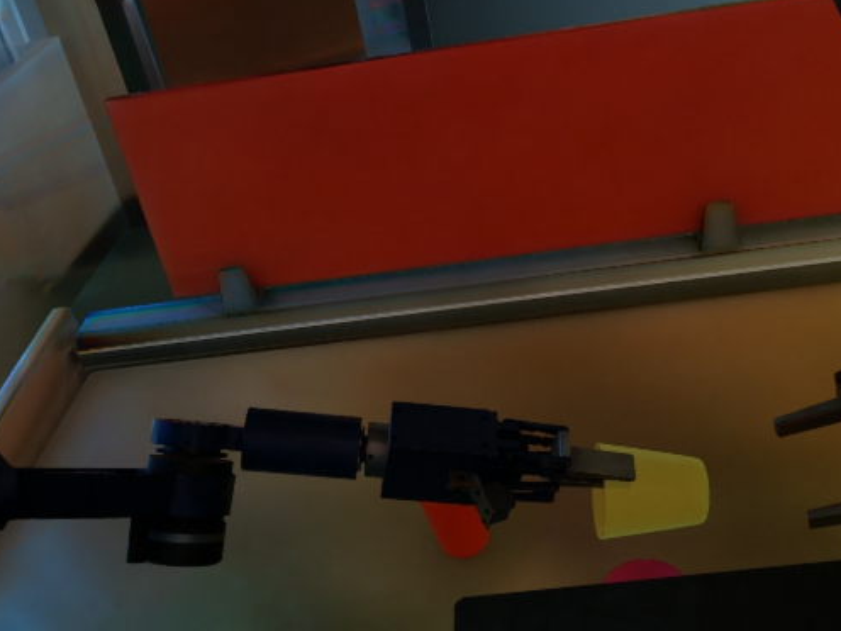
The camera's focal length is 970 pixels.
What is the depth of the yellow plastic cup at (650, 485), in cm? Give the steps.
Real size ≈ 6.4 cm
Endpoints: (650, 451), (650, 532)
Size in pixels = 532 − 451 = 81 px
Distance = focal length × real size ÷ size in pixels = 970 × 6.4 ÷ 81 = 76.6 cm
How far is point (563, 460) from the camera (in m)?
0.731
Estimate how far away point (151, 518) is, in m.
0.710
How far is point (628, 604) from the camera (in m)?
0.208
